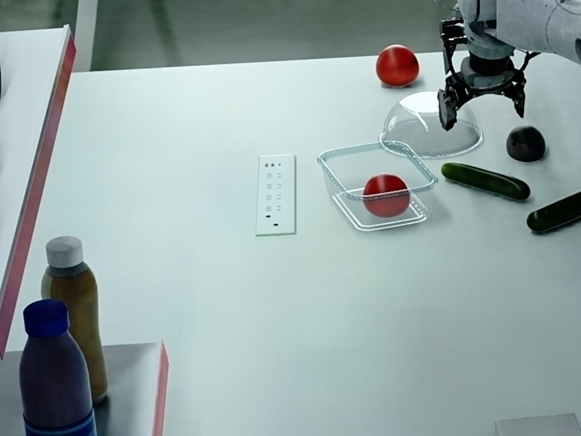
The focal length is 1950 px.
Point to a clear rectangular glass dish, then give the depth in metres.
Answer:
(367, 211), 2.828 metres

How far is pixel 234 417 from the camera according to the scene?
2.386 meters

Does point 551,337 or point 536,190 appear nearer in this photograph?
point 551,337

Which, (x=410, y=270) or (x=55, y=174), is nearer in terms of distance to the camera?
(x=410, y=270)

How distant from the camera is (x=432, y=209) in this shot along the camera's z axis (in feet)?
9.539

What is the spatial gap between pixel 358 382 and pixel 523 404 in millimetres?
213

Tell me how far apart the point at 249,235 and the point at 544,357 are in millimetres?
568

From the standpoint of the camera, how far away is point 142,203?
299.3 cm

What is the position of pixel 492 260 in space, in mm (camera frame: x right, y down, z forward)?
(284, 60, 2737)

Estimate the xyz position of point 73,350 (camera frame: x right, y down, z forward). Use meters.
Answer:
(-0.204, 0.125, 1.835)

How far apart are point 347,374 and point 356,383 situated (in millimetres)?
29

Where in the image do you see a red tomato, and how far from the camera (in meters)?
[393,69], 3.350 meters

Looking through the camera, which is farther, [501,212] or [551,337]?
[501,212]

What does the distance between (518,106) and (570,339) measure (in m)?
0.513

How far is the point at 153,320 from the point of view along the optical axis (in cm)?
263.3

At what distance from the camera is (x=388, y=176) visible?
9.392 ft

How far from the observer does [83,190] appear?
3053 mm

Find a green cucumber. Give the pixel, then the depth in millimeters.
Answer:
[574, 205], 2821 millimeters

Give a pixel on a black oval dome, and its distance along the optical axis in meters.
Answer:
(531,141), 3.046 meters

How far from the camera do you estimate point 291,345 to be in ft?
8.352

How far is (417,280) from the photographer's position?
269.4 cm
